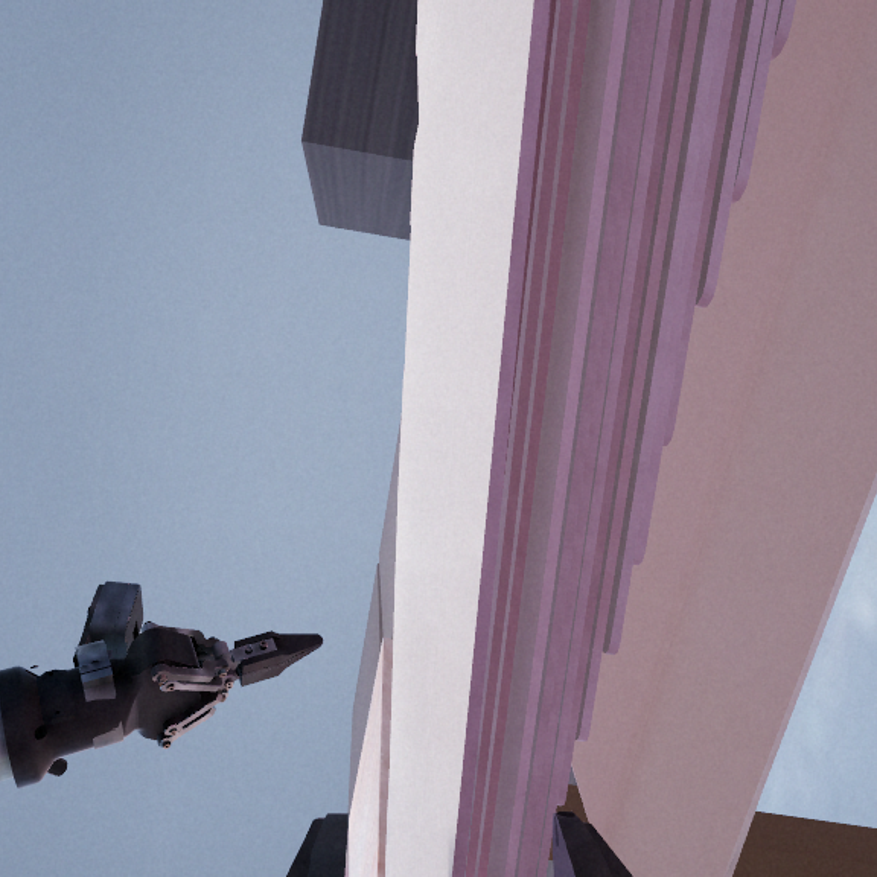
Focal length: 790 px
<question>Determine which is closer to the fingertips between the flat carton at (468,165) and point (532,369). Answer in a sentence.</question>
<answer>From the fingertips, the nearer of the flat carton at (468,165) and point (532,369) is point (532,369).</answer>
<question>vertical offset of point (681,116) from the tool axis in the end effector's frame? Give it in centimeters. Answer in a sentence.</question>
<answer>The TCP, moving up or down in the tool frame to center on point (681,116), needs to go 7.5 centimetres up.</answer>
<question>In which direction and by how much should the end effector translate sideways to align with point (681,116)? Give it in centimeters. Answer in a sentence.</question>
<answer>The arm's lateral step to align the jaws with point (681,116) is 2.4 centimetres right.</answer>
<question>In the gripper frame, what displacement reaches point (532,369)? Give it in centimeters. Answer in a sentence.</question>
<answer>Move the gripper 1.0 centimetres right, 4.9 centimetres up and 1.5 centimetres forward.</answer>
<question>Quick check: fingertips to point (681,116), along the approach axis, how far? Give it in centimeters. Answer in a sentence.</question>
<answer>The approach-axis offset between the TCP and point (681,116) is 1.4 centimetres.</answer>
